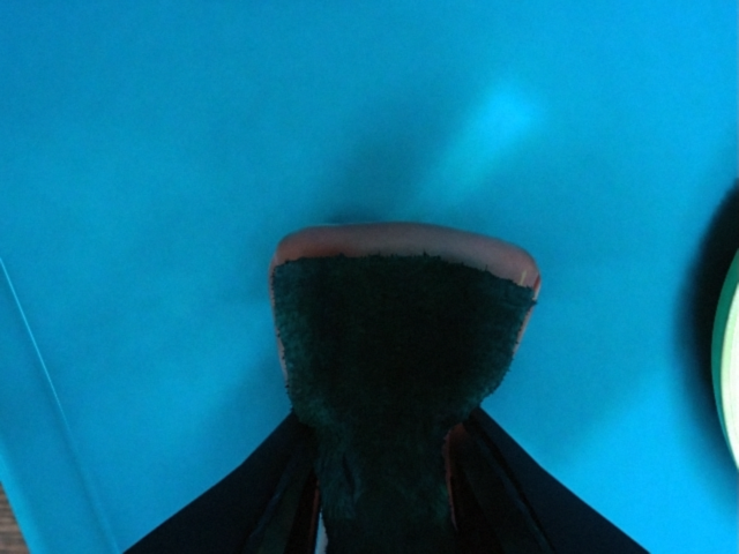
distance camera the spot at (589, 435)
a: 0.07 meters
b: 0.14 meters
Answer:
b
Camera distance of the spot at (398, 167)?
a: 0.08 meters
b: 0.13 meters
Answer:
b
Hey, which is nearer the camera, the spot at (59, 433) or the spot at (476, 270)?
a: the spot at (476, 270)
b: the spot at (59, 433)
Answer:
a
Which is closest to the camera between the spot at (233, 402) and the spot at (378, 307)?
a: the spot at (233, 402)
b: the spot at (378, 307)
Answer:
b
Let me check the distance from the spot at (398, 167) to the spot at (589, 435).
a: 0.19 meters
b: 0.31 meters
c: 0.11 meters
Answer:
c
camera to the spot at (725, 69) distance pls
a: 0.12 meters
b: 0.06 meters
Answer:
a
